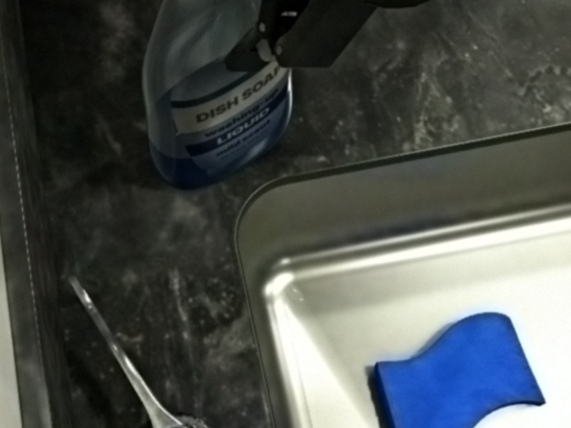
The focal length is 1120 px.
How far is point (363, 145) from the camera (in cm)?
74.9
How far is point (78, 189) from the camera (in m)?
0.749
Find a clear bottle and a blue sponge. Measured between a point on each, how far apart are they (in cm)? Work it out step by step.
Clear bottle: at (215, 116), depth ≈ 64.4 cm
Blue sponge: at (417, 410), depth ≈ 79.6 cm
Difference across the image ≈ 25.9 cm
Depth difference = 79.6 − 64.4 = 15.2 cm
Straight-line distance = √(difference across the image² + depth difference²) = √(25.9² + 15.2²) = 30.0 cm
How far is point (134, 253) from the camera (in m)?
0.727
